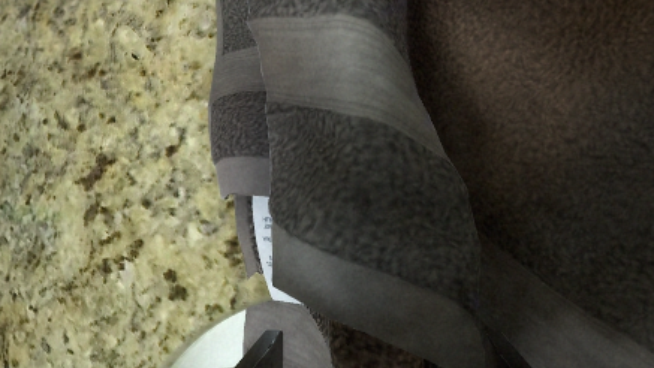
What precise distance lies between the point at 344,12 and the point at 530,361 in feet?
0.495

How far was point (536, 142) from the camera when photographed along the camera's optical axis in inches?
5.85

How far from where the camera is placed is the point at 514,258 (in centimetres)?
15.7

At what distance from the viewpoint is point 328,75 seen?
126 millimetres

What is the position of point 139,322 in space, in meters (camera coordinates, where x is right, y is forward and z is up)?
(-0.109, 0.264, -0.081)

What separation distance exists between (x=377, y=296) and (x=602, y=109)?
11.5 centimetres

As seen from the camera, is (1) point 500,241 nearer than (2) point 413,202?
No

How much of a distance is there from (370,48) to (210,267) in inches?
6.64

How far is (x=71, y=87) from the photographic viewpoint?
0.980 ft

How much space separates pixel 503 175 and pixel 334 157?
8.3 cm

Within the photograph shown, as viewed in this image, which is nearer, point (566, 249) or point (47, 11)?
point (566, 249)

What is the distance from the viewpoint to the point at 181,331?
0.249 m

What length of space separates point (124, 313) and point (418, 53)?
23.4 cm

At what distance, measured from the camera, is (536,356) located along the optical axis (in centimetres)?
15.3

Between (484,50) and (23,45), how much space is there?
0.339 metres

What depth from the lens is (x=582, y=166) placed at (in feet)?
0.463

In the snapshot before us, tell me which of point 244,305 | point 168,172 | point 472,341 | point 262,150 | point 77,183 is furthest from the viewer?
point 77,183

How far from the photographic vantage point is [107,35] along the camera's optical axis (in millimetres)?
284

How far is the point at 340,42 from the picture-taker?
0.403ft

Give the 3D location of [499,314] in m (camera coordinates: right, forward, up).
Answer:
(0.074, 0.163, -0.055)

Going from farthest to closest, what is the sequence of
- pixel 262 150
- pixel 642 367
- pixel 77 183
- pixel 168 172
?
pixel 77 183 > pixel 168 172 > pixel 262 150 > pixel 642 367

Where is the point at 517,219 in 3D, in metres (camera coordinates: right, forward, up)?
(0.078, 0.153, -0.014)

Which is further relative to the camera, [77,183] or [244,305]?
[77,183]
